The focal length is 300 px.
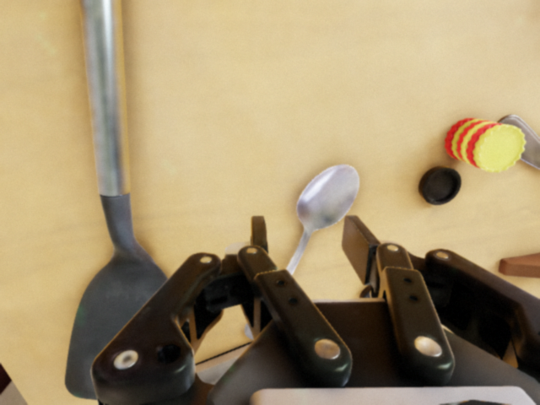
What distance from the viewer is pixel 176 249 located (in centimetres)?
25.2

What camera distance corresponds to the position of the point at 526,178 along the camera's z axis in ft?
0.816

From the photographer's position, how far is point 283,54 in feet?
0.662

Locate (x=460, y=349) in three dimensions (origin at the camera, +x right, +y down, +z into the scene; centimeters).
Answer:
(5.1, 4.0, 8.0)

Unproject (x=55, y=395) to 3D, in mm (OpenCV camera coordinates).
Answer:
(-221, 199, 306)

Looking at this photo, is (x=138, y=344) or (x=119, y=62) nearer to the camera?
(x=138, y=344)

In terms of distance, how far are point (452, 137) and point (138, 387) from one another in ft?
0.818

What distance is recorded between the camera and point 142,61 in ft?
0.648

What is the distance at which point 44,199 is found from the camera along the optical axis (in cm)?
22.8

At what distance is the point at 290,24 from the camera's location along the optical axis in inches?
7.68

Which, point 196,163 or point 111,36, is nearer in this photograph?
point 111,36

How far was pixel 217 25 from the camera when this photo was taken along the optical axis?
19.3 cm

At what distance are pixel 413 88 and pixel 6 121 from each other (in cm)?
28.8

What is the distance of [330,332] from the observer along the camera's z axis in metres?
0.076

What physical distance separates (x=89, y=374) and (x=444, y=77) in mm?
359

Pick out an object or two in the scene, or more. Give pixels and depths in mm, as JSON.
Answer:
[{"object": "black disc", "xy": [430, 184], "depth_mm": 240}, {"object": "silver spoon", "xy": [329, 189], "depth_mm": 234}, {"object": "yellow chip", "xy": [490, 157], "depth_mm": 203}]

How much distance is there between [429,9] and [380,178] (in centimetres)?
11.8

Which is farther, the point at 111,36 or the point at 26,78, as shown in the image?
the point at 26,78
